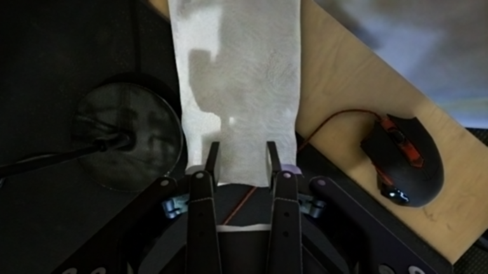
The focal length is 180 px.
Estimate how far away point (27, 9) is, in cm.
18.4
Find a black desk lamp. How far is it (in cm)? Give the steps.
Position in the image: (112, 130)
Opposite edges: (89, 176), (98, 87)
Apparent size = sqrt((98 - 89)^2 + (176 - 87)^2) = 89 px
True size: about 9.9 cm
Distance = focal length * true size / apparent size = 180 * 9.9 / 89 = 20.0 cm
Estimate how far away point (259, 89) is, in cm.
18.2
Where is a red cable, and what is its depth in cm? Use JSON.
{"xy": [368, 111], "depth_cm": 20.8}
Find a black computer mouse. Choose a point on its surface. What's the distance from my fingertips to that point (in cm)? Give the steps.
Where the fingertips would meet: at (243, 150), depth: about 15.3 cm
Black computer mouse: at (409, 162), depth: about 19.3 cm
Ahead = object depth - fingertip depth = 19.3 - 15.3 = 4.0 cm
Right of the fingertips: about 17.7 cm
Down from the fingertips: about 1.5 cm
Total distance = sqrt(ahead^2 + right^2 + down^2) = sqrt(4.0^2 + 17.7^2 + 1.5^2) = 18.2 cm
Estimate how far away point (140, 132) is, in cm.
19.8
